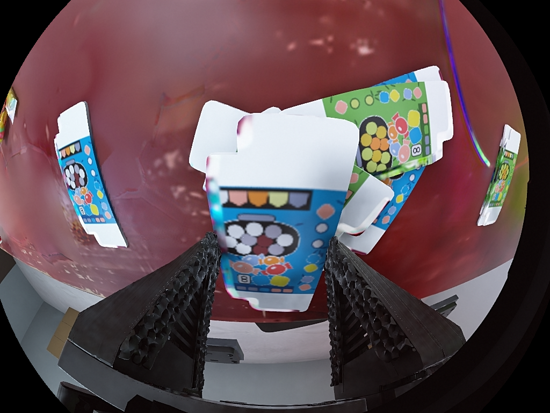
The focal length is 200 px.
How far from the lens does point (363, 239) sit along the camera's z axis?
0.151 metres

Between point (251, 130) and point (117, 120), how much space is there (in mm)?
113

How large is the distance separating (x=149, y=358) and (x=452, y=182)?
233mm

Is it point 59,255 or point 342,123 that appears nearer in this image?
point 342,123

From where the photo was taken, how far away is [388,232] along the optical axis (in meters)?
0.158

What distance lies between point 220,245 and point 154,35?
0.138m

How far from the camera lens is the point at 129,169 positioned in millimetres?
119

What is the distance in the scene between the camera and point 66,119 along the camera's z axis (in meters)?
0.087

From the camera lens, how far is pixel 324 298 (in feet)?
0.652

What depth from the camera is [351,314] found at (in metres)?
0.070

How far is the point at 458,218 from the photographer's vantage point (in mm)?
158

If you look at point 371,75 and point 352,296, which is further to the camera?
point 371,75

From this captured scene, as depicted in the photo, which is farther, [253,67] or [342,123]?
[253,67]

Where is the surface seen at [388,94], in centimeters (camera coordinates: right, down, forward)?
(6.9, -6.9, 9.5)

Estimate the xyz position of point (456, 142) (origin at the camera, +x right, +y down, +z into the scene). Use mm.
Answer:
(158, -56, 117)

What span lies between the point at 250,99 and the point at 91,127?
0.417 feet

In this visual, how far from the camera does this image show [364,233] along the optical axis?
0.148m
